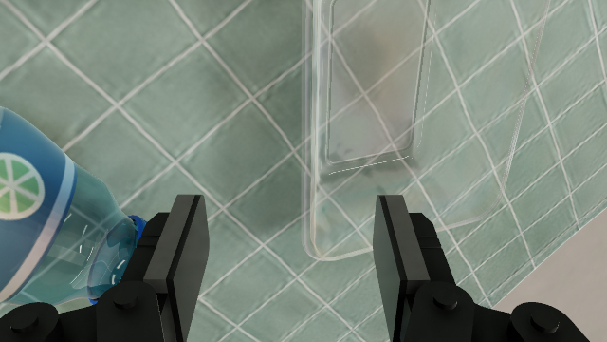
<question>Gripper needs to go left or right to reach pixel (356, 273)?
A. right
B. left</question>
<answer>A</answer>
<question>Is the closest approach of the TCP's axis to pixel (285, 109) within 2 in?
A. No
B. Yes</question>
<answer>B</answer>
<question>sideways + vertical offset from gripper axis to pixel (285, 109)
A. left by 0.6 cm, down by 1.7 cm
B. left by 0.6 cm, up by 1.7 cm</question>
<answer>A</answer>
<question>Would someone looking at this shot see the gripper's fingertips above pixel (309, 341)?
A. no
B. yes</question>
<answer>B</answer>
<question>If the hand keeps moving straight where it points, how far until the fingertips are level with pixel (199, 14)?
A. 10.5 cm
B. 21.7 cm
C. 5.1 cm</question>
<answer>A</answer>
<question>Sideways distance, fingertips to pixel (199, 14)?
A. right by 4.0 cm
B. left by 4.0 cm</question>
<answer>B</answer>
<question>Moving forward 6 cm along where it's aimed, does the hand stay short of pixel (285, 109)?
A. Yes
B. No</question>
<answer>A</answer>
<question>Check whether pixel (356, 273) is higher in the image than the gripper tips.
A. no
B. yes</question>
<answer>A</answer>
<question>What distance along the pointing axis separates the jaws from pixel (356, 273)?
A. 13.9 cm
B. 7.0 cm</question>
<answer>A</answer>
